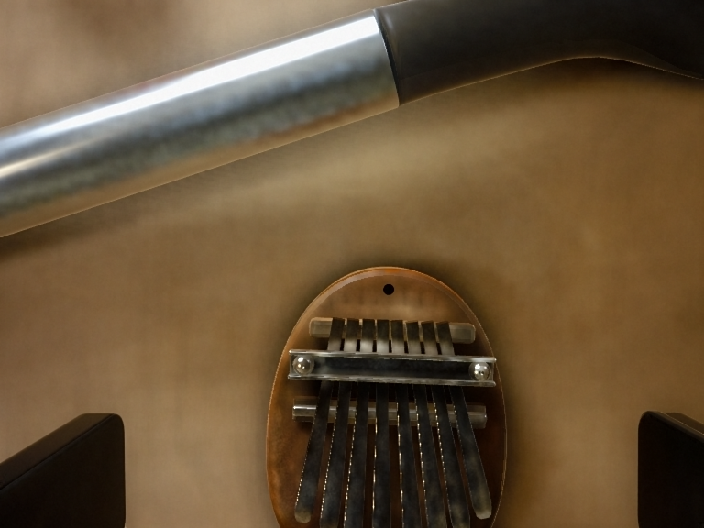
How far does the small brown wooden thumb piano near x=397, y=409 lie from the point of view of this shot? I need it in mm. Spell it out.
=> One hundred nineteen millimetres
For the point at x=544, y=475 and the point at x=450, y=29, how much farther from the camera is the first? I need it in mm. Spell it out.
=> Thirty-two millimetres
the depth at the point at x=93, y=16? I need it in mm. Spell it out.
=> One hundred forty millimetres
Depth reading at the point at x=179, y=19? I need it in mm. Spell it out.
=> One hundred forty millimetres
I'm wondering how far the small brown wooden thumb piano near x=397, y=409 is from the point at x=93, y=16. I need it in mm. Spell it out.
=> One hundred sixteen millimetres
From where this photo was taken, how far away is the point at x=407, y=462? I need it in mm. Spell it out.
=> One hundred seventeen millimetres
